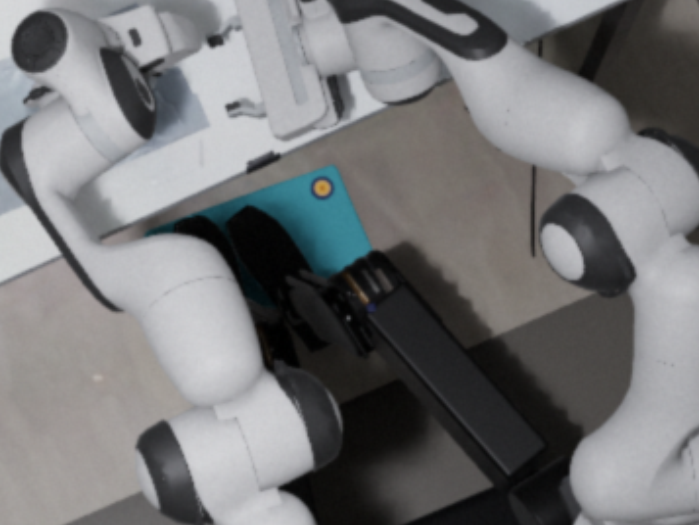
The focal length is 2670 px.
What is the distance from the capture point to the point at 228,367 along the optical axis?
267.1 centimetres

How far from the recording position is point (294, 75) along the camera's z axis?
3206 mm

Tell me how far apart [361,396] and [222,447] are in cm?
136.4

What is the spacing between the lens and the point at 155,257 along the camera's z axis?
8.944 ft

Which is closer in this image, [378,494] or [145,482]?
[145,482]

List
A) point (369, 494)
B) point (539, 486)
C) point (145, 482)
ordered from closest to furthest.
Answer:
point (145, 482) → point (539, 486) → point (369, 494)

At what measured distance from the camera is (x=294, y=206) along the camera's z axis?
13.429ft

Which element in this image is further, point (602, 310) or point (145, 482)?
point (602, 310)

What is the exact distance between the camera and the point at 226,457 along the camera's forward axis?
2702 millimetres

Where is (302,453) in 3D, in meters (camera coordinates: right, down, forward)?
(-0.048, 0.195, 2.729)

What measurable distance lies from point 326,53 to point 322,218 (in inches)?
36.45

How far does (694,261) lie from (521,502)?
68.1 centimetres

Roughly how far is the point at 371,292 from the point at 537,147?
2.163 feet

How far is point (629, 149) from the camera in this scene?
113.68 inches

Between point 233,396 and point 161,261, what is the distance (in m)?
0.158

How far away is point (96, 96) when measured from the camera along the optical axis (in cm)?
282.2

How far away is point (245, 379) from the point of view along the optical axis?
2688mm

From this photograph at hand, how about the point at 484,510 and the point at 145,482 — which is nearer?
the point at 145,482

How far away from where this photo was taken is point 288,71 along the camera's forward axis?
320.8 centimetres

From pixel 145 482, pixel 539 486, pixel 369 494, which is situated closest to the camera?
pixel 145 482

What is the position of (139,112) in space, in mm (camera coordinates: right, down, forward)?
(-223, -160, 2836)

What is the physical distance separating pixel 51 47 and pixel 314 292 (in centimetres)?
83.4

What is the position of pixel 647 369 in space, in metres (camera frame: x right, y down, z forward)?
(0.322, 0.116, 2.912)
